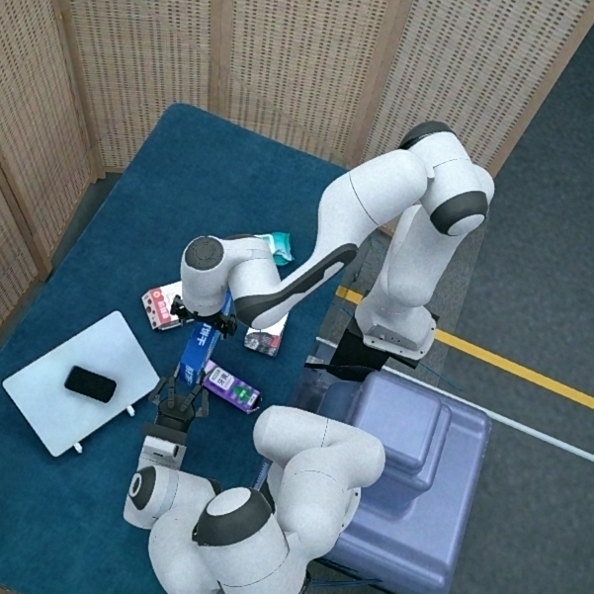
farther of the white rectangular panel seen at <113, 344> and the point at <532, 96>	The point at <532, 96>
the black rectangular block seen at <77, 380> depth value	1.45 metres
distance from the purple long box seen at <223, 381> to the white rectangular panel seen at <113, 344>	0.28 metres
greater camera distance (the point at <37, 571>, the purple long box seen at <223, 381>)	The purple long box seen at <223, 381>
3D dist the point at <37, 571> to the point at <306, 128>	1.70 metres
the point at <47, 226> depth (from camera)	2.37 metres
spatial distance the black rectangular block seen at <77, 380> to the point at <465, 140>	1.43 metres
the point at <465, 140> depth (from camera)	2.13 metres
